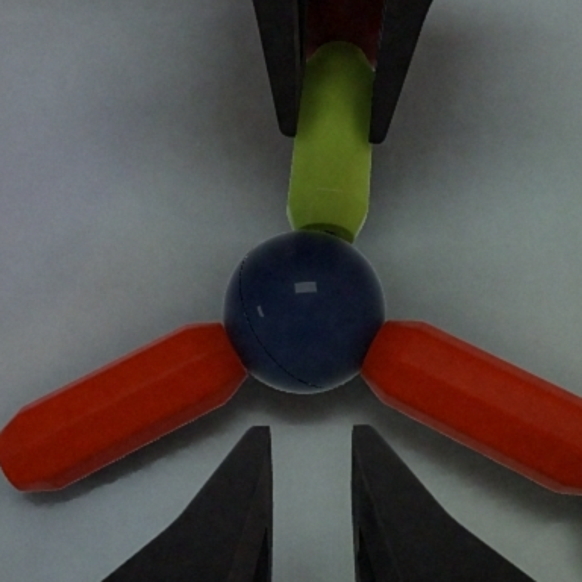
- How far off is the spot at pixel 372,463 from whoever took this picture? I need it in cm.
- It's 9.2 centimeters away.
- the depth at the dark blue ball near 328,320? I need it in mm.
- Estimated at 142 millimeters.
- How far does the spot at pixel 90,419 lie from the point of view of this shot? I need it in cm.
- The spot at pixel 90,419 sits about 14.7 centimeters away.
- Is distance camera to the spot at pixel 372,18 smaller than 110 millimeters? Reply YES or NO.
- NO
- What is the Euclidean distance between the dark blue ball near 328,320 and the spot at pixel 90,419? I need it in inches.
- About 2.0 inches apart.
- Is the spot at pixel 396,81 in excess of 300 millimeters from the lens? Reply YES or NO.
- NO
